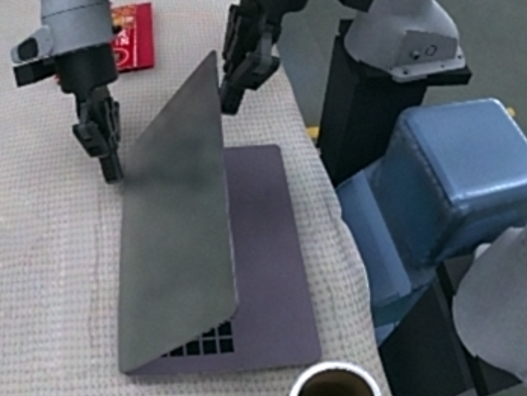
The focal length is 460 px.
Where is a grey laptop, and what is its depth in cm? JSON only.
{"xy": [184, 281], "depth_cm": 36.0}
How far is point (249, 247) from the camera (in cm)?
52.1
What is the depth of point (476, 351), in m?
0.427
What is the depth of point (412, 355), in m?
0.573
